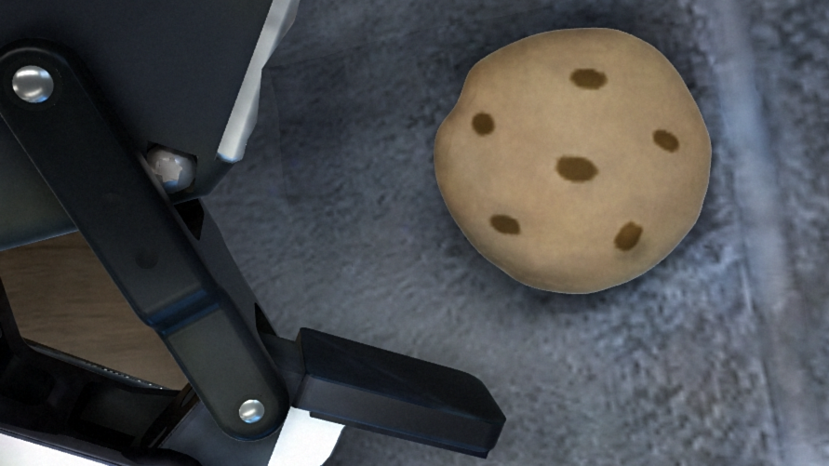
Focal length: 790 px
(1) width of the beige cookie near column 593, row 114? Use centimeters.
Solution: 5.1cm
(2) What depth would a depth sensor at the camera report for the beige cookie near column 593, row 114? Use centimeters.
Solution: 14.2cm
